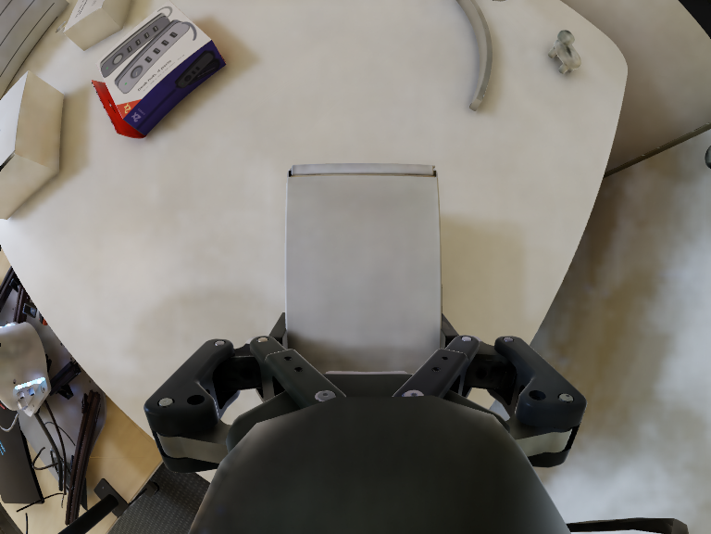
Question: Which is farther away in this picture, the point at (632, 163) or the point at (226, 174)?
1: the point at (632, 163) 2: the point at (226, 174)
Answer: 1

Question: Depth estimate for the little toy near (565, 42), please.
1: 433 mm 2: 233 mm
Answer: 2

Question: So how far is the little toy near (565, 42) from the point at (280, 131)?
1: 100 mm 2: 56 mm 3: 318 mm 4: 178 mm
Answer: 3

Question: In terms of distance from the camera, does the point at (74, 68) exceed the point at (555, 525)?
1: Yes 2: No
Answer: 1

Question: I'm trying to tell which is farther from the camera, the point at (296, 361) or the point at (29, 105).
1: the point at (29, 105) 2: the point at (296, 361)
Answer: 1

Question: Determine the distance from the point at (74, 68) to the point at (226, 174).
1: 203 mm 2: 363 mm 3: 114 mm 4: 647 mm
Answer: 2

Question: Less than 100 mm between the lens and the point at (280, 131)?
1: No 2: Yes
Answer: 1

